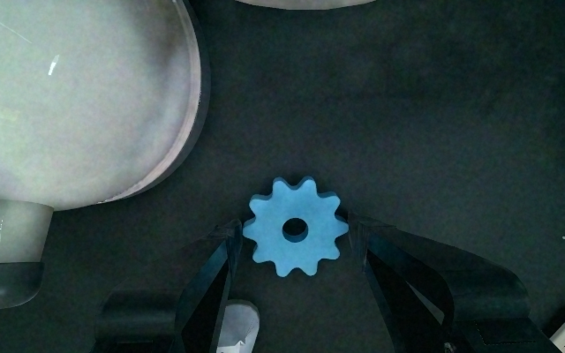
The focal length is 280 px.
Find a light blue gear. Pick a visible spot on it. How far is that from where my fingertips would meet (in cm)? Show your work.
Where the fingertips would meet: at (293, 219), depth ≈ 14.8 cm
Light blue gear: at (283, 199), depth ≈ 14.0 cm
Ahead = object depth − fingertip depth = 14.0 − 14.8 = -0.8 cm
Right of the fingertips ≈ -0.5 cm
Down from the fingertips ≈ -1.1 cm
Straight-line distance = √(ahead² + right² + down²) = √((-0.8)² + (-0.5)² + (-1.1)²) = 1.4 cm
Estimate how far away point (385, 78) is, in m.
0.138
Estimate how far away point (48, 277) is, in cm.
15.6
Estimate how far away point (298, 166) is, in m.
0.146
